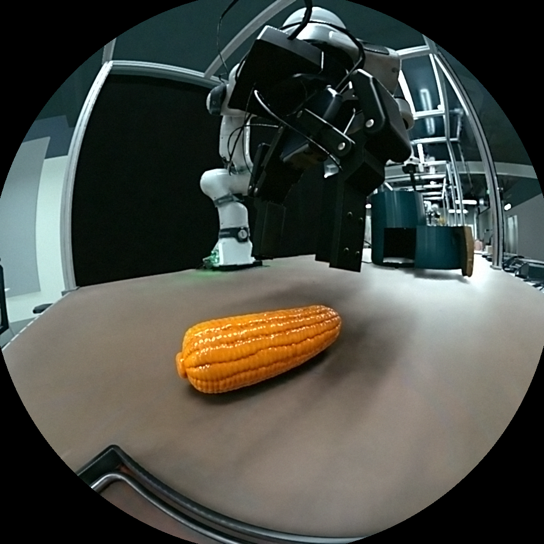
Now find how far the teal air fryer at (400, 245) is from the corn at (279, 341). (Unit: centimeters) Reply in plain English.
Straight-line distance, the corn at (279, 341) to the teal air fryer at (400, 245): 78.2 cm.

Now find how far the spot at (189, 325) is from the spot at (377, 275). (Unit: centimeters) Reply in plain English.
Straight-line distance, the spot at (377, 275) to the spot at (189, 325): 45.9 cm.

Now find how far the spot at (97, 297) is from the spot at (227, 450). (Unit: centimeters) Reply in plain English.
Straight-line distance, the spot at (227, 450) to the spot at (97, 297): 51.8 cm.

